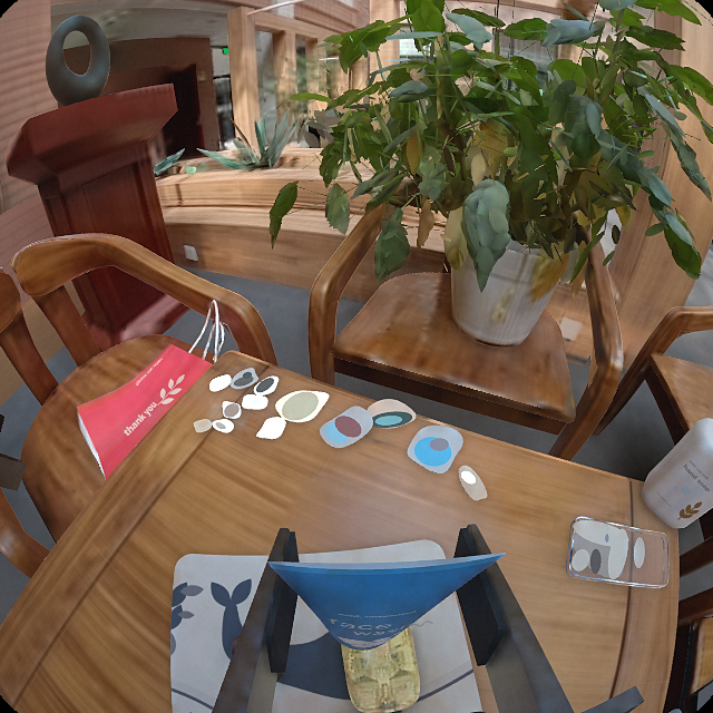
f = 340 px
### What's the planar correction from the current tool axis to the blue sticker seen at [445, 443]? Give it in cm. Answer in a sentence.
To center the blue sticker seen at [445, 443] on the tool axis, the gripper moves 9.3 cm to the right and 7.1 cm down.

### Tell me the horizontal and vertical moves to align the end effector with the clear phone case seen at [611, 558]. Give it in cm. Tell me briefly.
25.7 cm to the right and 14.9 cm down, roughly.

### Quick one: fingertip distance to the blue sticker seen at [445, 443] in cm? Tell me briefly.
About 26.6 cm straight-line.

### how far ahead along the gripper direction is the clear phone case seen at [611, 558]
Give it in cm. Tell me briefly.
Still 8.3 cm.

